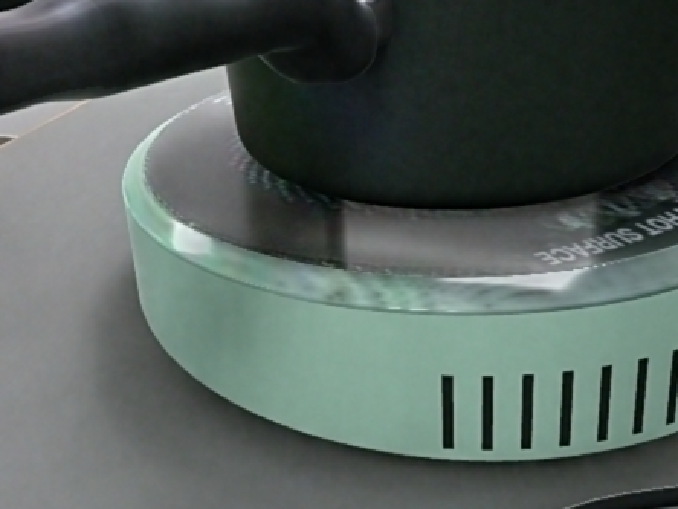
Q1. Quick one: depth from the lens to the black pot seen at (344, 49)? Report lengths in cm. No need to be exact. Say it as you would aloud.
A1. eighteen centimetres

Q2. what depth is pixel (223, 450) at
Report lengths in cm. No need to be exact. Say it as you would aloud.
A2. twenty-five centimetres

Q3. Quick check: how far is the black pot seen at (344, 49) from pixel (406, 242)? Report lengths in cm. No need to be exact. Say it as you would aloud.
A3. seven centimetres

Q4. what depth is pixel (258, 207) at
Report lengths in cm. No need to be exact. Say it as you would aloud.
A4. twenty-six centimetres

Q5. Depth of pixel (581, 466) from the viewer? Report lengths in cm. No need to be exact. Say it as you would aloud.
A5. twenty-five centimetres

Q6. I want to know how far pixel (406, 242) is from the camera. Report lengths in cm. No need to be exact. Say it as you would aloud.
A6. twenty-three centimetres

